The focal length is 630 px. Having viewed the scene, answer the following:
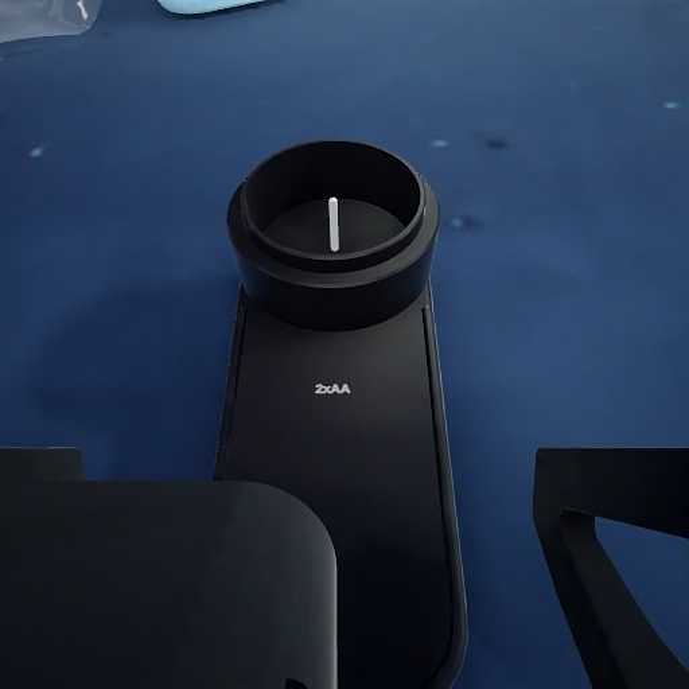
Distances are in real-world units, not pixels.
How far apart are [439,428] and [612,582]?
5.6 centimetres

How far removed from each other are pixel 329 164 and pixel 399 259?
4.6 cm

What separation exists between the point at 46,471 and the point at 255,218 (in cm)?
9.5

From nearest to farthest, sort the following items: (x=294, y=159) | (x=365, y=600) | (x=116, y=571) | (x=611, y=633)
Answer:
(x=116, y=571), (x=611, y=633), (x=365, y=600), (x=294, y=159)

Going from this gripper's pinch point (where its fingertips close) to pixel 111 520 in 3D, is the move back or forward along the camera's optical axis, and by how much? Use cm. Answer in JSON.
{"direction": "back", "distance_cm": 8.3}

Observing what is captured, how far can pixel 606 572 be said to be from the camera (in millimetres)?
98

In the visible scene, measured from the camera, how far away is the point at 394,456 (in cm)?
14.2

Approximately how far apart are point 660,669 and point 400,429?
0.237 ft

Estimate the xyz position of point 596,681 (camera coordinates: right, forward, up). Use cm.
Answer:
(3.7, 9.1, -4.9)

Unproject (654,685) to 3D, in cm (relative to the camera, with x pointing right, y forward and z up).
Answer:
(4.1, 8.4, -4.5)

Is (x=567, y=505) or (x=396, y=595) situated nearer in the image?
(x=567, y=505)

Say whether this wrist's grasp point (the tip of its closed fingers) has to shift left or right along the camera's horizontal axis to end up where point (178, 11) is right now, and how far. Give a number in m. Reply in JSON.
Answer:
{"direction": "left", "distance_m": 0.079}

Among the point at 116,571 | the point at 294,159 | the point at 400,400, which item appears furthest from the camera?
the point at 294,159

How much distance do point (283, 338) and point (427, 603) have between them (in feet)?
0.242

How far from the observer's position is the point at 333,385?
0.154 metres

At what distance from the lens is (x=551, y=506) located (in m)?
0.109

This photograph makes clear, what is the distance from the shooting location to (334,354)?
16.0 cm

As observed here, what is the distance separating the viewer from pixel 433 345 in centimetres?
16.3

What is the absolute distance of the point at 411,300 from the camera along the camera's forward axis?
0.168 meters

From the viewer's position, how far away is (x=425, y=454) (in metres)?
0.143

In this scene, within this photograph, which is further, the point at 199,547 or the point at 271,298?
the point at 271,298

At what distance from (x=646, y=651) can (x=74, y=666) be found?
8.8 cm

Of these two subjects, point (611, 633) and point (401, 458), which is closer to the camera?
point (611, 633)

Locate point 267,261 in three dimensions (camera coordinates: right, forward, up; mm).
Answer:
(-19, 156, 20)

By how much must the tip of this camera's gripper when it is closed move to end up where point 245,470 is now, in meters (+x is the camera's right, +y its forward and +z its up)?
(-0.016, 0.022, -0.002)

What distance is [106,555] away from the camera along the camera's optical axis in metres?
0.032

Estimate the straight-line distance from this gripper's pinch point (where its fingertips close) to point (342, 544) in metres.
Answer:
0.020
